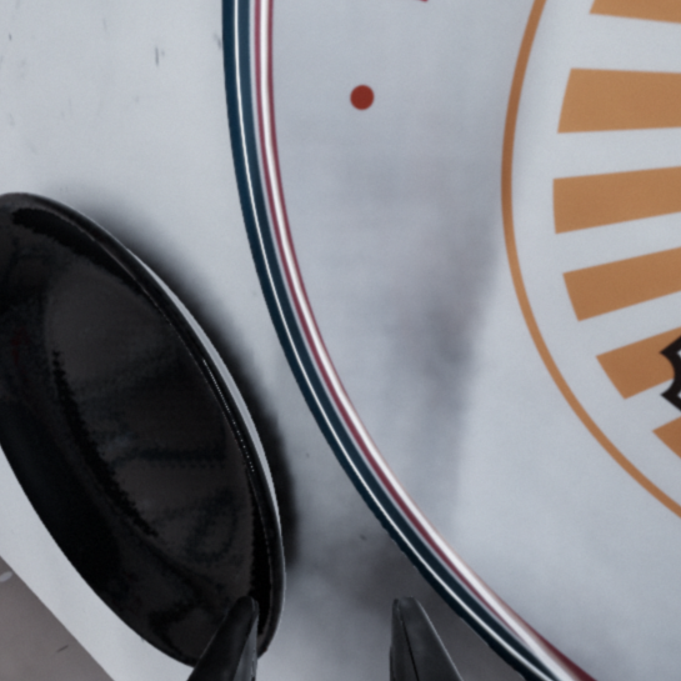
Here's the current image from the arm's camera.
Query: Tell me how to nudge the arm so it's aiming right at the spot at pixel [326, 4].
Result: Right 0.002 meters / up 0.106 meters.
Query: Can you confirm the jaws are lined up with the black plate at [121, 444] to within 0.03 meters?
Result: No.
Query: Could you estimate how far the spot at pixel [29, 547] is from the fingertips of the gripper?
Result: 0.288 meters.
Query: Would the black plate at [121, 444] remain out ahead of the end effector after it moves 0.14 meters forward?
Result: No.
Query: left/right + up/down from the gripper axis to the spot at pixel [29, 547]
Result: Left 0.194 meters / down 0.146 meters.
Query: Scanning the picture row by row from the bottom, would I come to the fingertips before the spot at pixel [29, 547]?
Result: Yes.
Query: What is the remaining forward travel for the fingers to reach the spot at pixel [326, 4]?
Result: 0.010 meters.
